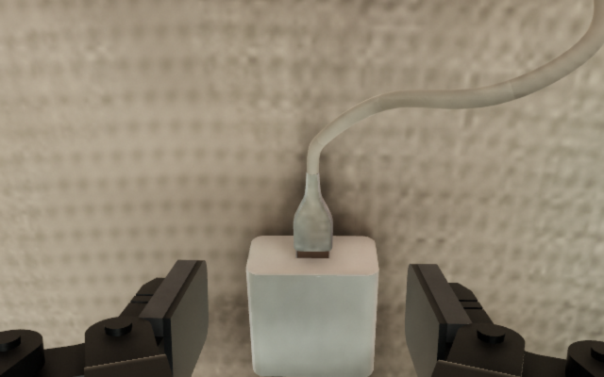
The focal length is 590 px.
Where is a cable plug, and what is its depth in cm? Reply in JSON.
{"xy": [308, 240], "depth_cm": 22.1}
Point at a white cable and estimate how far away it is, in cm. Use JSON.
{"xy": [525, 84], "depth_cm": 12.1}
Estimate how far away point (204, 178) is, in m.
0.23
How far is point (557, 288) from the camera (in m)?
0.25
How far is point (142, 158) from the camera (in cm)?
22.8
